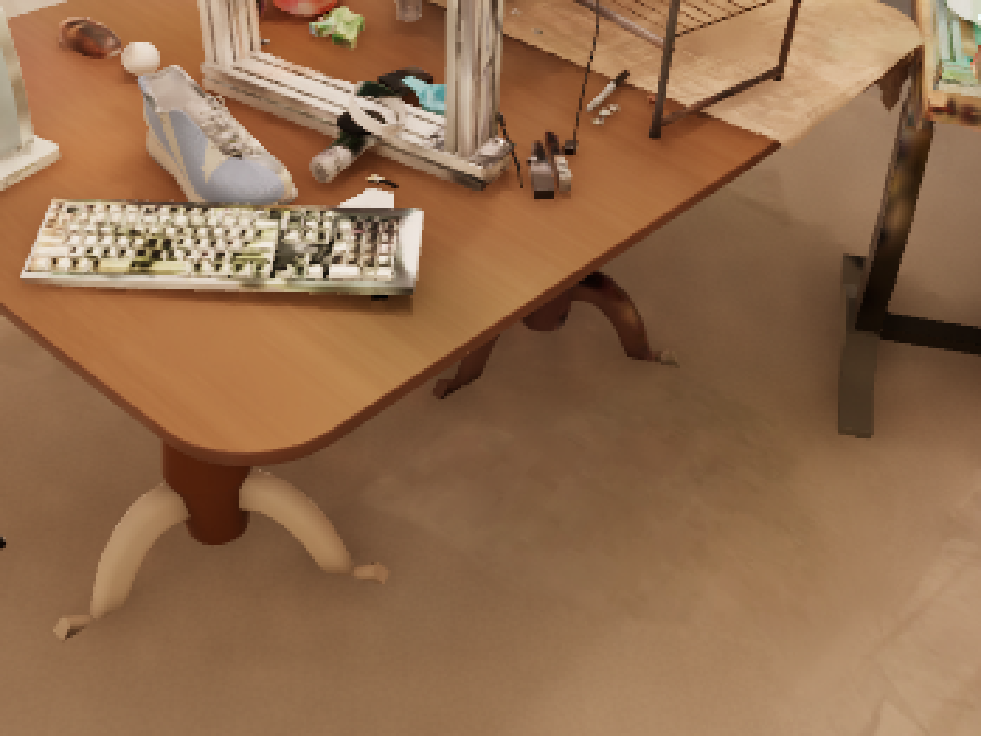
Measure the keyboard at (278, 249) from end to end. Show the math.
Actual span ≈ 44.1 cm
Endpoints: (37, 241), (418, 255)
Span in the image = √((418 - 37)² + (255 - 241)²) = 381 px
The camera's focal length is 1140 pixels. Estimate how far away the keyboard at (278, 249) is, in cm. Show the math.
Distance from the camera = focal length × actual span / span in the image = 1140 × 44.1 / 381 = 132.0 cm
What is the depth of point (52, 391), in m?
2.24
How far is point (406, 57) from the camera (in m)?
1.77
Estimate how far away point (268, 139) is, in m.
1.57
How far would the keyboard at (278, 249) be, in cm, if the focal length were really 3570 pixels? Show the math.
Distance from the camera = focal length × actual span / span in the image = 3570 × 44.1 / 381 = 413.2 cm
